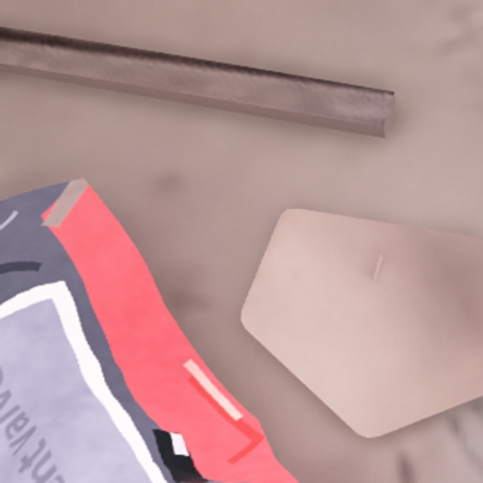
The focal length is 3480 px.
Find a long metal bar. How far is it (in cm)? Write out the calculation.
Position in the image: (312, 98)
Edges: (191, 104), (198, 59)
Apparent span = √((198 − 191)² + (104 − 59)²) = 46 px
Real span ≈ 1.8 cm
Distance from the camera = focal length × real span / apparent span = 3480 × 1.8 / 46 = 136.2 cm
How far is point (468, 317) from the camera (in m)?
1.28
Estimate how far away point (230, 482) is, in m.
1.22
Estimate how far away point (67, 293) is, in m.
1.25
